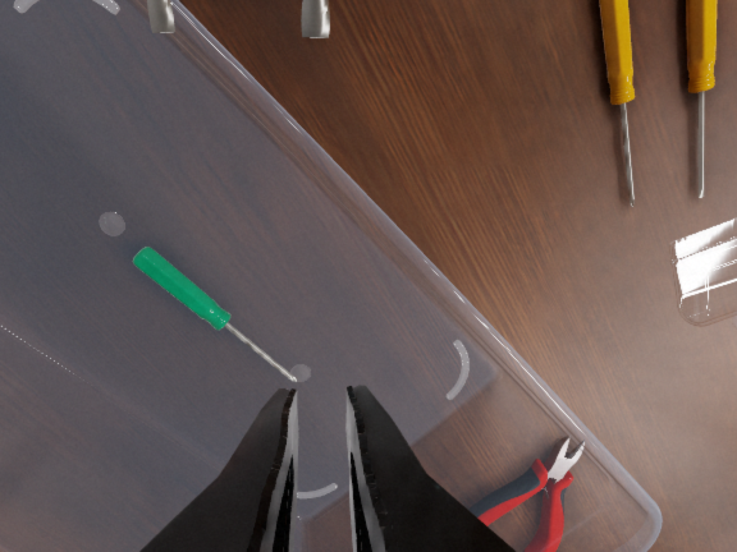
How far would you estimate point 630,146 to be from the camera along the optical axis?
212 mm

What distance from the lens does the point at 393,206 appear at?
205 mm

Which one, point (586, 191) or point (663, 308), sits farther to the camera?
point (663, 308)

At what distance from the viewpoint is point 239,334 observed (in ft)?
0.688

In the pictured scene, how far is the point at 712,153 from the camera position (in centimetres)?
22.0

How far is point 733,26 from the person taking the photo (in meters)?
0.199

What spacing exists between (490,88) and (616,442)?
0.759ft

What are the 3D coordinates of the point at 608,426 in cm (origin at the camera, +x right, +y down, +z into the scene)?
(14.5, 9.2, 27.9)

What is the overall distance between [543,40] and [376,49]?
0.070 meters

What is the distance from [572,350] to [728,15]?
166mm

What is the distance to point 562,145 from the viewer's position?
0.679 feet

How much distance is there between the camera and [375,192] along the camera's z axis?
0.201m

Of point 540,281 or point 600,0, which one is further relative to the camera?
point 540,281

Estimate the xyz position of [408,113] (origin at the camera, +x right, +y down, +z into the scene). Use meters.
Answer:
(0.017, -0.072, 0.190)

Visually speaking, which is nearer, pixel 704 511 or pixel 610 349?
pixel 610 349

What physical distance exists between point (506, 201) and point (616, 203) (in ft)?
0.182

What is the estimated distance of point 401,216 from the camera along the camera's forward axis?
0.207m
